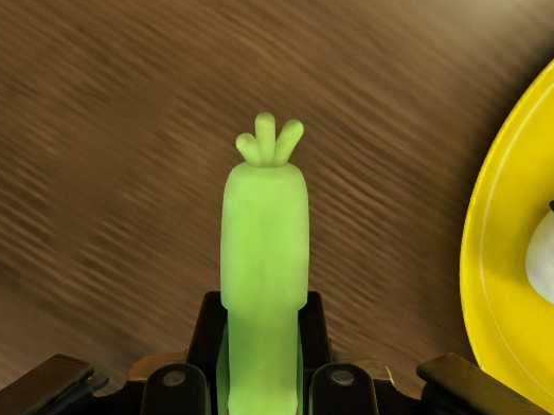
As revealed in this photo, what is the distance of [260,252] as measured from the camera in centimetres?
15.2

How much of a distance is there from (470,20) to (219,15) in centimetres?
7.8

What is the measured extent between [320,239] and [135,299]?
0.069 metres

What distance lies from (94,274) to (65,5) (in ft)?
0.296

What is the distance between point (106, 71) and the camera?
21.1 cm

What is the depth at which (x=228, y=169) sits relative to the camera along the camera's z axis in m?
0.222

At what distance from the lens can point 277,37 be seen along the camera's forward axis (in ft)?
0.685

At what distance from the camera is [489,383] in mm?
122

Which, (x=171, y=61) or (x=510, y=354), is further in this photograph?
(x=510, y=354)

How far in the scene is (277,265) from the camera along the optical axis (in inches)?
6.03

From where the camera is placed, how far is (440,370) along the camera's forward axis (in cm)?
12.6

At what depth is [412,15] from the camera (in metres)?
0.207

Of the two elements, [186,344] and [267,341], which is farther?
[186,344]

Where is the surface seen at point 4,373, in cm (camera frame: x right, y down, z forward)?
(-10.0, 6.1, 24.5)

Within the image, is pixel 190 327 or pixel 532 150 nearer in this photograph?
pixel 532 150

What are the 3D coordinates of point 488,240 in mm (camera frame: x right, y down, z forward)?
(72, 11, 227)

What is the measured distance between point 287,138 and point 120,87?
8.6 cm
